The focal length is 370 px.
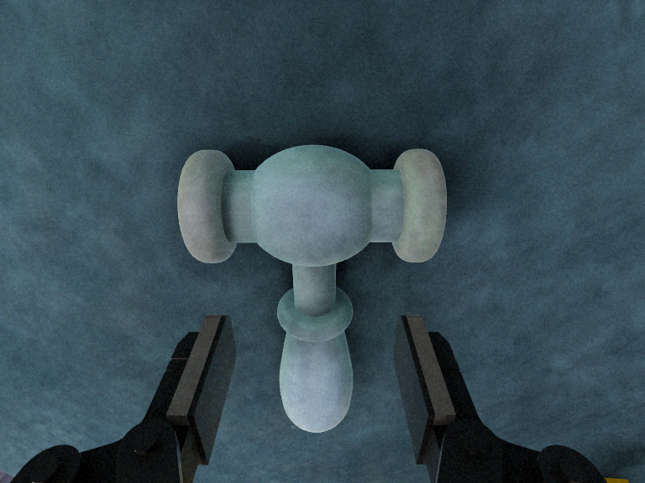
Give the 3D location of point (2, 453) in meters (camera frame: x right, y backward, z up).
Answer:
(-0.188, -0.220, -0.124)

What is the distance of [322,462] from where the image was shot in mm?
225

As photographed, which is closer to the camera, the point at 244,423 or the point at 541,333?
the point at 541,333

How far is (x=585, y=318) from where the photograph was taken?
160mm

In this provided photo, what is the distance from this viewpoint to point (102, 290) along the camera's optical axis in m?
0.155

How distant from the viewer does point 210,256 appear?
10.6 centimetres

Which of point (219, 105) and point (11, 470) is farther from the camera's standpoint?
point (11, 470)

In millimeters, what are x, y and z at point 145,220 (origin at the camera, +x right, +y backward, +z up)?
(-65, -138, 8)

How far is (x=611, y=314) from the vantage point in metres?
0.159

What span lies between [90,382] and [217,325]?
0.119 metres

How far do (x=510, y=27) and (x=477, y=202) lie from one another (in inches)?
2.11

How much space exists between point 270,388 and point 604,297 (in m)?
0.155

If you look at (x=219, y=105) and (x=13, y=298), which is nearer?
(x=219, y=105)

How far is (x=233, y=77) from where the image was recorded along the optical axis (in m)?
0.111

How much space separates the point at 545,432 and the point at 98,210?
245mm

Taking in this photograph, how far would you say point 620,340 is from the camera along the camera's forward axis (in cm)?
16.7

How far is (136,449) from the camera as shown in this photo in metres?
0.080

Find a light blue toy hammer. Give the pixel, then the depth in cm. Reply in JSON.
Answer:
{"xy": [284, 210], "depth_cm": 9.7}
